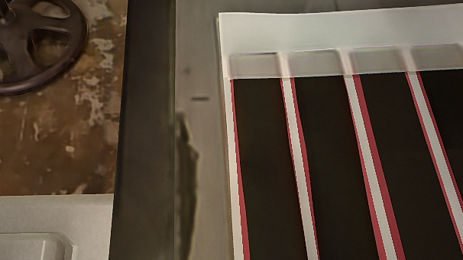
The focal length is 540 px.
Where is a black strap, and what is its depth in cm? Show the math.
Pixel: (335, 206)
Opposite edges: (315, 232), (371, 222)
Size in the image = sqrt((371 - 315)**2 + (232 - 222)**2) = 57 px
True size ~ 2.7 cm
Depth = focal length * true size / size in the image = 540 * 2.7 / 57 = 25.6 cm
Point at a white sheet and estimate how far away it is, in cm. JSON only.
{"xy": [291, 55], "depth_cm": 31.0}
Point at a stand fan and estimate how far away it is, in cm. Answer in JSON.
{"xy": [26, 29], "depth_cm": 146.6}
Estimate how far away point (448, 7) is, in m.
0.327
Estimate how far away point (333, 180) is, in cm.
26.3
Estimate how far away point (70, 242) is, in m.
0.819
